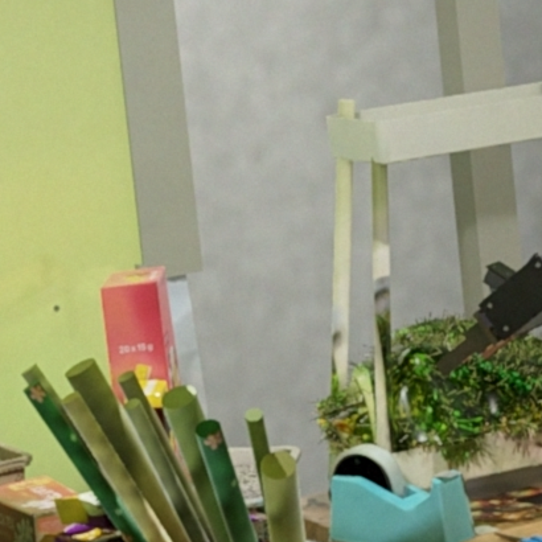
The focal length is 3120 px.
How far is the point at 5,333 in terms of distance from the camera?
3671mm

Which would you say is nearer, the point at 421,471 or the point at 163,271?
the point at 163,271

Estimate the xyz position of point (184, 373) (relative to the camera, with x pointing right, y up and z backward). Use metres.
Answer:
(-0.105, -0.125, -3.799)

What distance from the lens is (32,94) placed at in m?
3.659

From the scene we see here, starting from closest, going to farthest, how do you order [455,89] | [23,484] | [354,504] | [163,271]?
[23,484] < [163,271] < [354,504] < [455,89]

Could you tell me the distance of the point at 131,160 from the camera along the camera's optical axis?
372.1 centimetres

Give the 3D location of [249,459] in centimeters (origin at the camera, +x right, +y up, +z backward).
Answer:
(-2.3, -20.0, -331.7)

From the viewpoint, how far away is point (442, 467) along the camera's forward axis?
3.603m

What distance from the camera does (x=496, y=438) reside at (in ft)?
11.915

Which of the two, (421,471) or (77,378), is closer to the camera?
(77,378)

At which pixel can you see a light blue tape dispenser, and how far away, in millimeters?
(361, 476), 3509 millimeters

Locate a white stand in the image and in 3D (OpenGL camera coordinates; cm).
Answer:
[401,131], at (14.8, 15.8, -353.8)

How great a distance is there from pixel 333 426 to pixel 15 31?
59.2cm

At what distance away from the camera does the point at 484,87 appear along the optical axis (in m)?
3.928

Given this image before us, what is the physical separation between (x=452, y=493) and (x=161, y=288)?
0.470 metres

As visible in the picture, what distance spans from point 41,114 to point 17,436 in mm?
382

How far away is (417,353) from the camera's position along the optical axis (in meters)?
3.619

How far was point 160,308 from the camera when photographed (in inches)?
124.11

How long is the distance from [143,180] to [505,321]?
872 mm
